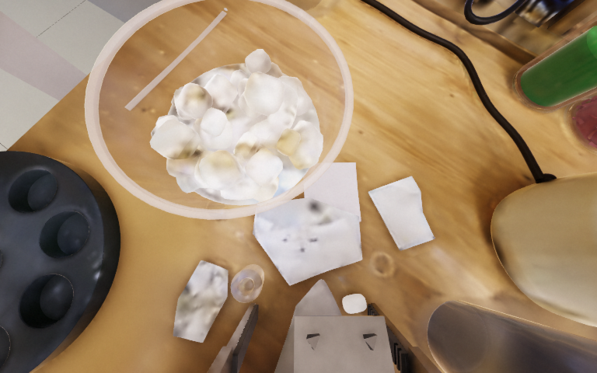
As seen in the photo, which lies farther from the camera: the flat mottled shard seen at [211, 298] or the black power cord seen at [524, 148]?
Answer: black power cord
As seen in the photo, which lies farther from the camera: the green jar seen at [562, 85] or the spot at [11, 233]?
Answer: green jar seen at [562, 85]
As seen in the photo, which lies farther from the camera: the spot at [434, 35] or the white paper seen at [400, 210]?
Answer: spot at [434, 35]
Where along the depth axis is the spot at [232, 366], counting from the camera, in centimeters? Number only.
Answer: 10
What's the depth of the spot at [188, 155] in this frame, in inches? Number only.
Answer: 3
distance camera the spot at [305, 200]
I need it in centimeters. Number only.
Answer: 18
